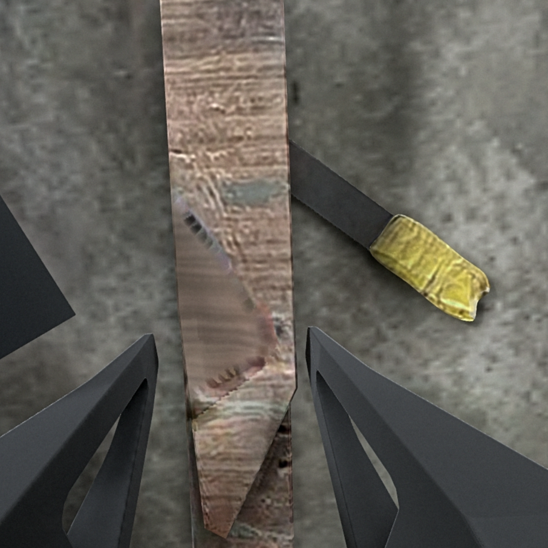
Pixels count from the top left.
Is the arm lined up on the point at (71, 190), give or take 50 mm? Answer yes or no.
No
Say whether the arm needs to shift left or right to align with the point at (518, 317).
Right
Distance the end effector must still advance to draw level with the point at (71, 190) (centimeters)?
4.4 cm
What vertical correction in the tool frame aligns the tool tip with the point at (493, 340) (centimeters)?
1.8 cm down
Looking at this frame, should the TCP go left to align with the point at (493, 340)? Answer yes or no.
No
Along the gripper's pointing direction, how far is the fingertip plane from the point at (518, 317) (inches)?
0.8 in
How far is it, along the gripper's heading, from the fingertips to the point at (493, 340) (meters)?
0.018 m
